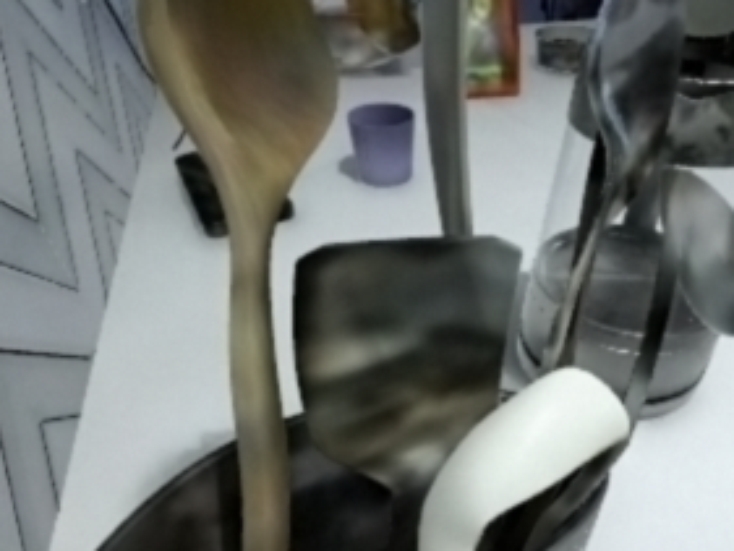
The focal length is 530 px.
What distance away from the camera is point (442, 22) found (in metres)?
0.196

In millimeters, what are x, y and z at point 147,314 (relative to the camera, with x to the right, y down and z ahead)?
(-193, 46, 537)

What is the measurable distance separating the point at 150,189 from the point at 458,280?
656 millimetres

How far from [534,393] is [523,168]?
0.646 m

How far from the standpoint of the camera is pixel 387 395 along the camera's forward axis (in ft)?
0.646

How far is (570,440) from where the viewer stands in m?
0.133

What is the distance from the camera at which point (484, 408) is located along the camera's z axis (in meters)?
0.201

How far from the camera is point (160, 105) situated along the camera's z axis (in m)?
1.018

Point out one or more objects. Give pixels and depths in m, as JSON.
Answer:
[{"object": "white rice paddle", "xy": [570, 432], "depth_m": 0.134}, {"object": "round wooden spoon", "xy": [212, 69], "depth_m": 0.186}, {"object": "grey turner", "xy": [408, 343], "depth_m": 0.188}, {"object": "thin grey spatula", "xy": [445, 50], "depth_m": 0.194}, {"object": "metal serving spoon", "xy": [703, 223], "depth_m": 0.169}]

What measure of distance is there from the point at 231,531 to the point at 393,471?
8.1cm

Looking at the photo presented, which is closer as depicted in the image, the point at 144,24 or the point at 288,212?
the point at 144,24

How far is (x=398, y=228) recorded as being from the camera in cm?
63.1

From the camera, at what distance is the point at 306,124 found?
20.9cm

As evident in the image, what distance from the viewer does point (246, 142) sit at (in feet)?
0.620

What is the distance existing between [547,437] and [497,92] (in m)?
0.932

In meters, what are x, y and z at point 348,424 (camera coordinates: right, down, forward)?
(-0.004, 0.059, 0.201)

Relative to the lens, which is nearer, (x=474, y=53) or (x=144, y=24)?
(x=144, y=24)
